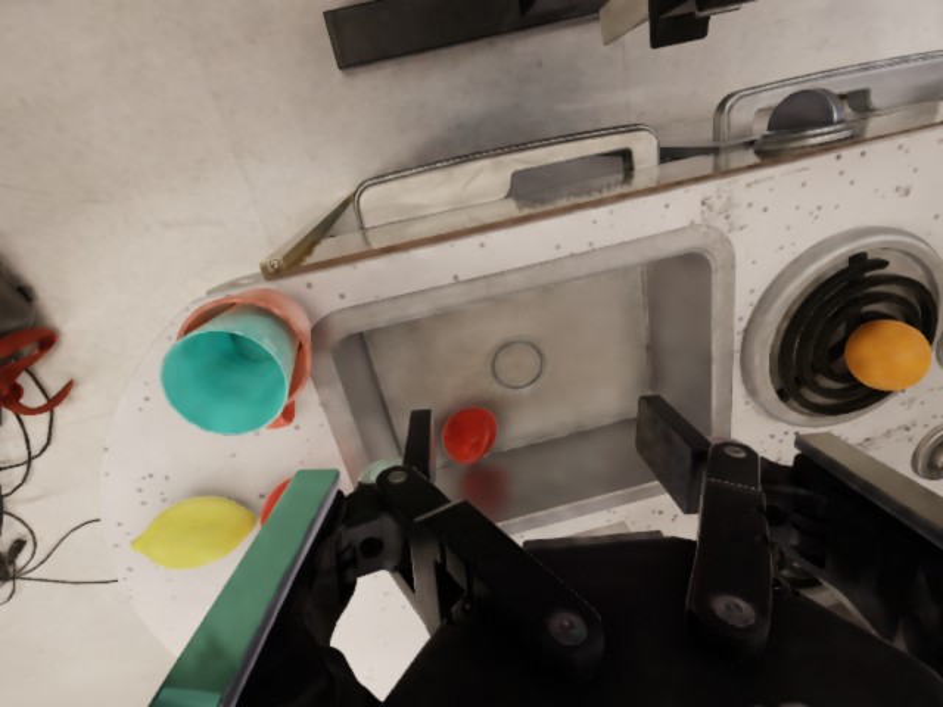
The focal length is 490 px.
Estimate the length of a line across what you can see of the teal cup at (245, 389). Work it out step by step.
True size: about 4.9 cm
Edge pixels: (205, 324), (267, 425)
Size in pixels = sqrt((267 - 205)^2 + (425 - 324)^2) = 119 px
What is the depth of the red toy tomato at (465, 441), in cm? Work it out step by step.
True size: about 4.5 cm
Edge pixels: (455, 462), (482, 408)
Size in pixels = sqrt((482 - 455)^2 + (462 - 408)^2) = 60 px
Distance from the camera = focal length * true size / size in pixels = 490 * 4.5 / 60 = 36.8 cm
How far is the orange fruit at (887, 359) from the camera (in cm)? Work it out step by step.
True size: about 4.0 cm
Edge pixels: (887, 319), (887, 390)
Size in pixels = 390 - 319 = 71 px
Distance from the camera = focal length * true size / size in pixels = 490 * 4.0 / 71 = 27.6 cm
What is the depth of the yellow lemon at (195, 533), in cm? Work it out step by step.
True size: about 4.1 cm
Edge pixels: (168, 506), (220, 558)
Size in pixels = sqrt((220 - 168)^2 + (558 - 506)^2) = 74 px
Distance from the camera = focal length * true size / size in pixels = 490 * 4.1 / 74 = 27.1 cm
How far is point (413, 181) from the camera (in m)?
0.364
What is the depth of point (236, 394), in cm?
23.0
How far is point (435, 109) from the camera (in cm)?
73.3
